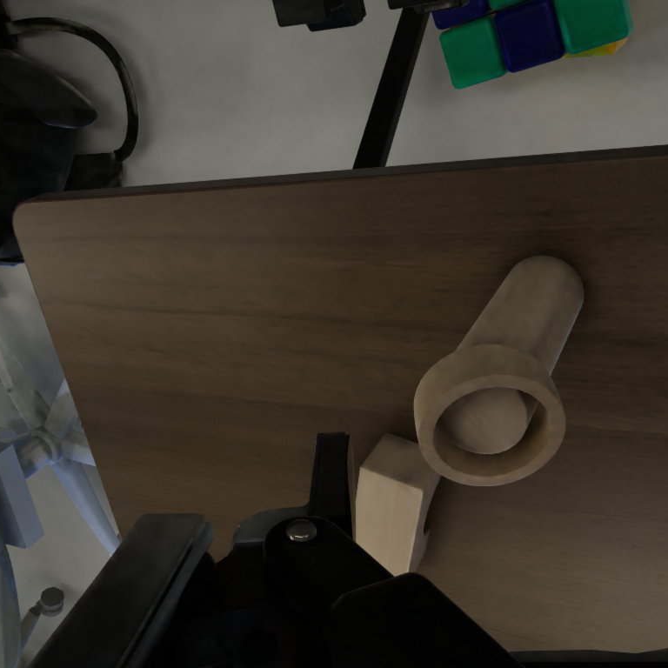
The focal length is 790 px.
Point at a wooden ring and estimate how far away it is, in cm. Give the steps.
Location: (478, 370)
Endpoints: (417, 438), (557, 392)
Span in the image = √((557 − 417)² + (438 − 392)²) = 147 px
True span ≈ 4.0 cm
Depth = focal length × true span / span in the image = 790 × 4.0 / 147 = 21.5 cm
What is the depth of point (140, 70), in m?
1.179
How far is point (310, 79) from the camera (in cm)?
106.5
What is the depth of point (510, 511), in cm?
35.0
